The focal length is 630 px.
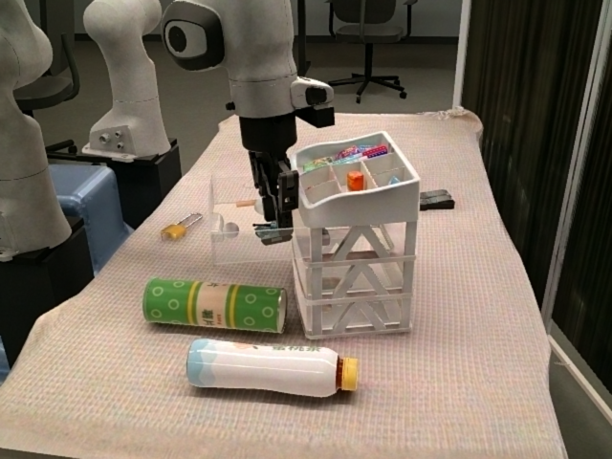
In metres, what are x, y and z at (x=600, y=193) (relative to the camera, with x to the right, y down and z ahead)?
(0.772, -0.094, 1.650)

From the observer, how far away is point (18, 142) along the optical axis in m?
1.07

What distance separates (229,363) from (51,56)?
2.271 feet

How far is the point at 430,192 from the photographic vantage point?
1339 mm

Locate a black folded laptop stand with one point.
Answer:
(443, 202)

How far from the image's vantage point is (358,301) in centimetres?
89.6

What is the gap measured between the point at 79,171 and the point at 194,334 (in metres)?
0.69

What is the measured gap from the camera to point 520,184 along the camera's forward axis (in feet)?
6.39

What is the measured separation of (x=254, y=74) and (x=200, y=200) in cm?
63.1

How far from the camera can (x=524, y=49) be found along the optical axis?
181.7 centimetres

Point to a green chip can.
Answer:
(266, 302)

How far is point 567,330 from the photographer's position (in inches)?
73.42

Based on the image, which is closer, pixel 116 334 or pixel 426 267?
pixel 116 334

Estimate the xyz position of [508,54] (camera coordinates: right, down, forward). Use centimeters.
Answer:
(60.3, -52.3, 187.4)

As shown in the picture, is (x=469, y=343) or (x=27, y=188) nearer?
(x=469, y=343)

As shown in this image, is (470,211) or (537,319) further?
(470,211)

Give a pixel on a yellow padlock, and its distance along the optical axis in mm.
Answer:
[169,231], 1202 mm

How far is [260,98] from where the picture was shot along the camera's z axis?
781 millimetres

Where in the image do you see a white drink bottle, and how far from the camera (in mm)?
(209, 368), 796 mm

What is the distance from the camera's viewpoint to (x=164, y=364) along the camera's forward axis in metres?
0.87

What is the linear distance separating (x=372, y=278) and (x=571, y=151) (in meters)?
1.12
